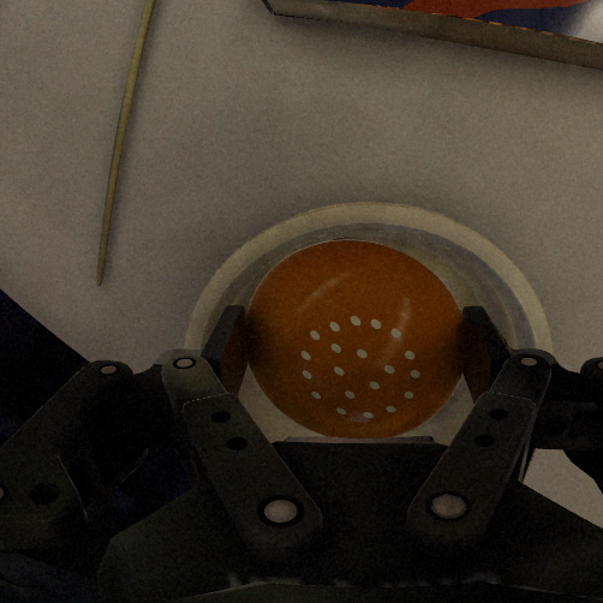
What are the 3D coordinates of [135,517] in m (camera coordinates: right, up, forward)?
(-0.469, -0.626, 1.369)

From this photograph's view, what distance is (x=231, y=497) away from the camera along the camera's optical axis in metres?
0.079

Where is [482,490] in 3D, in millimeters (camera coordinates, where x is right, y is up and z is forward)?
(27, -31, 77)

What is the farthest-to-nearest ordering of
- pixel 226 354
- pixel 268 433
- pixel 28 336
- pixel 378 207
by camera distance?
pixel 28 336
pixel 268 433
pixel 378 207
pixel 226 354

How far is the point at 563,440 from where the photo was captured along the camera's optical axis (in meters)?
0.116

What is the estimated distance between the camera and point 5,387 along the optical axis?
4.189 feet

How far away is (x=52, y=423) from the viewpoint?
100 millimetres

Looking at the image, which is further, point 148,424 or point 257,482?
point 148,424

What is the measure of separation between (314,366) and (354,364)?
1.2cm

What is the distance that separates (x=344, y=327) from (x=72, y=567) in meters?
0.096

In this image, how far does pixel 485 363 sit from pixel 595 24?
5.71 inches

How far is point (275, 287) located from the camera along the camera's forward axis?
0.158 meters

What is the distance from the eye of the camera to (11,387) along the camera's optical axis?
1273 millimetres

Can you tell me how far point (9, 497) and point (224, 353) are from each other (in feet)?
0.230

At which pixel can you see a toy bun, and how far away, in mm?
(383, 376), 151 mm

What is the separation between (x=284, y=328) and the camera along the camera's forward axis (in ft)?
0.511

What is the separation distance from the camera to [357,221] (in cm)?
18.9

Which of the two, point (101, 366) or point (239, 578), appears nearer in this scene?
point (239, 578)
